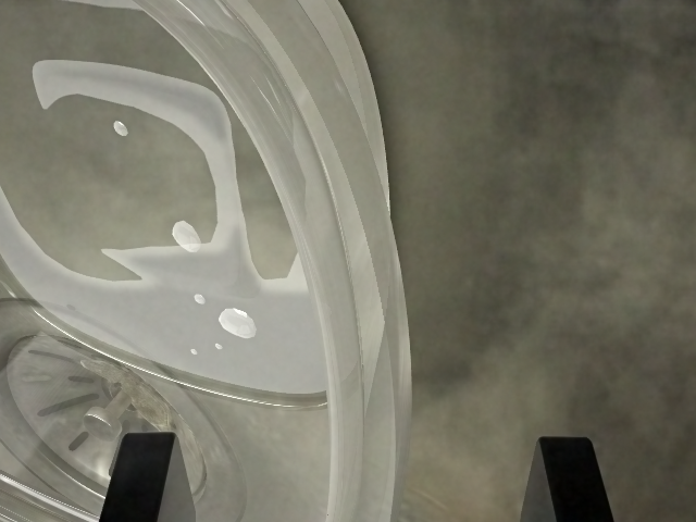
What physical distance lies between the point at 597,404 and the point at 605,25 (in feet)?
0.283

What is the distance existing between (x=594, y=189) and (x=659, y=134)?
0.053 ft

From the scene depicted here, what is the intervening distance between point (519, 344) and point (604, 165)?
49mm

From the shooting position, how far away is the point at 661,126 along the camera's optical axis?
133mm

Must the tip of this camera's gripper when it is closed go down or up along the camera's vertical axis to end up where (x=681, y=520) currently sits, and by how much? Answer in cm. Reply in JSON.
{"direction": "down", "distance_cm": 3.1}

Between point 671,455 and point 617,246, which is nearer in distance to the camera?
point 617,246

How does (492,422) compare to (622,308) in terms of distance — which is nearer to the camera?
(622,308)

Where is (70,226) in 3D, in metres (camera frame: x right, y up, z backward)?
(-0.075, 0.009, -0.213)

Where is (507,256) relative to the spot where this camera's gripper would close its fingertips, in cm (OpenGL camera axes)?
(3.2, 3.0, -4.8)

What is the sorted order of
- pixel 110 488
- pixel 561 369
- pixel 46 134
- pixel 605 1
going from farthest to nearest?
pixel 46 134 → pixel 561 369 → pixel 605 1 → pixel 110 488

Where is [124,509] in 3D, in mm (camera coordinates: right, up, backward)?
(-27, -30, -97)

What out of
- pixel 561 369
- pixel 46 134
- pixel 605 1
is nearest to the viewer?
pixel 605 1

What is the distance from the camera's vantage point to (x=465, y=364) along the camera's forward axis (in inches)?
7.29

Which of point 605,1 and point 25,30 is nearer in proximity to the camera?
point 605,1

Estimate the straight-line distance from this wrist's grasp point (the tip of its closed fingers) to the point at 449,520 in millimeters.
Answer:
116

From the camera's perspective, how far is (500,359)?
180 mm

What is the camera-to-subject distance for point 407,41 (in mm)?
143

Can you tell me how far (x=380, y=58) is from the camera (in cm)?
14.7

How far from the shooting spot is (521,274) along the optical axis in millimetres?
163

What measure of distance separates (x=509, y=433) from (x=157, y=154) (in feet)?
0.354

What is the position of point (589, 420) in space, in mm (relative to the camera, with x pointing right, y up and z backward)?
(55, -36, -178)

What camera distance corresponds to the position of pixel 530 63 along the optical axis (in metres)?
0.136

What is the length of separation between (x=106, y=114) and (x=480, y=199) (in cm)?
9.0

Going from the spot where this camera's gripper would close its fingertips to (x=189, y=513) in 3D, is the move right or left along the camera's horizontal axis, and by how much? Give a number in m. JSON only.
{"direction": "left", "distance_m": 0.024}

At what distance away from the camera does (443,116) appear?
14.9 cm

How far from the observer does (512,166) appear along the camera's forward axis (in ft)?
0.491
